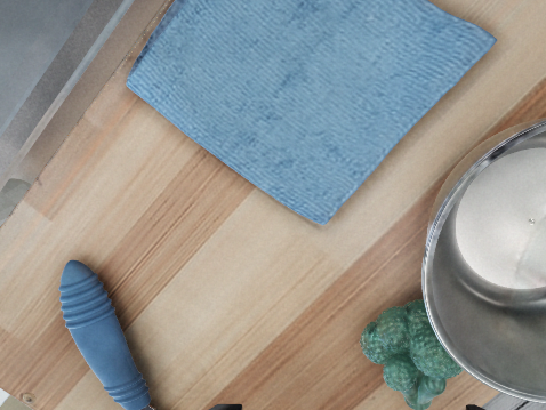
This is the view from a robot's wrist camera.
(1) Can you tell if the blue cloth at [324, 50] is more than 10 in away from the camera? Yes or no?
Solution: no
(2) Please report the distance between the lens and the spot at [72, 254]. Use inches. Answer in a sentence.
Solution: It's 9.2 in away.
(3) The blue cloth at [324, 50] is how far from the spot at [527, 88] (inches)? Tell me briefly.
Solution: ~3.5 in
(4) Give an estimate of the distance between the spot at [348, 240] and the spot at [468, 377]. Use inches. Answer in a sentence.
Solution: That's roughly 4.0 in.
